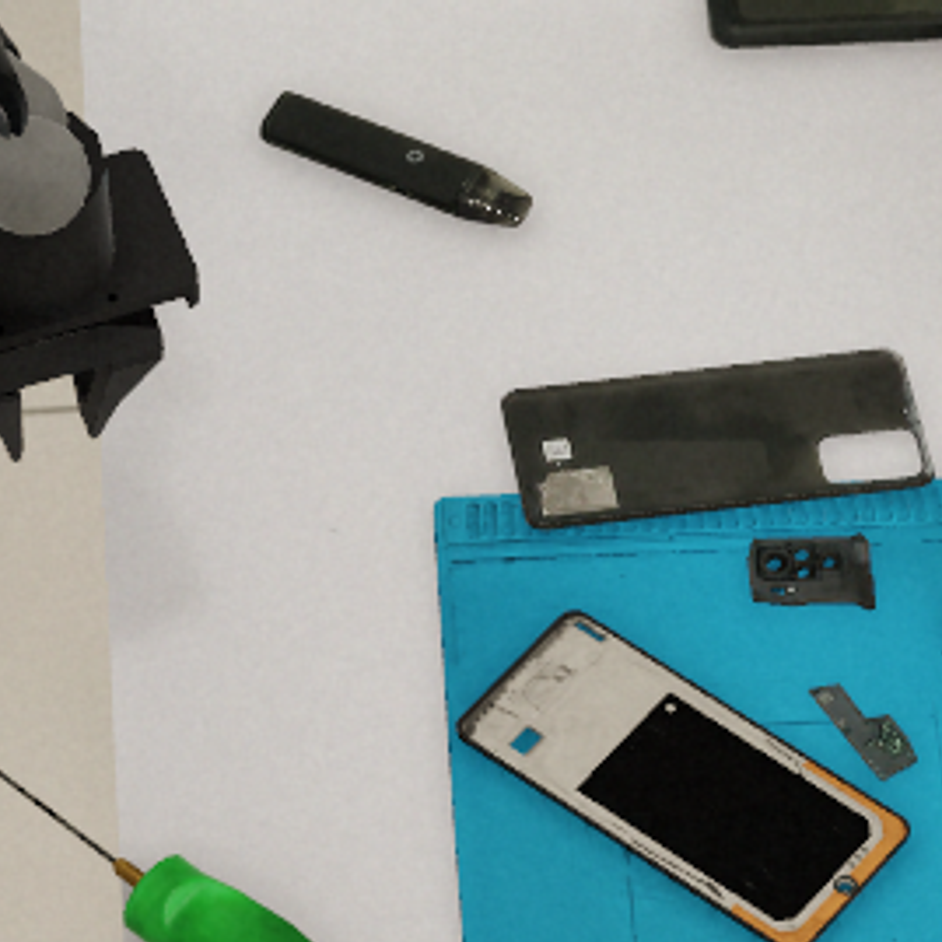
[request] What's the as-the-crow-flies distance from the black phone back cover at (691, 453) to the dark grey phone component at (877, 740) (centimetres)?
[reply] ~15 centimeters
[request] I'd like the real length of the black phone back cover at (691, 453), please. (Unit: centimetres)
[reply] ~15 centimeters
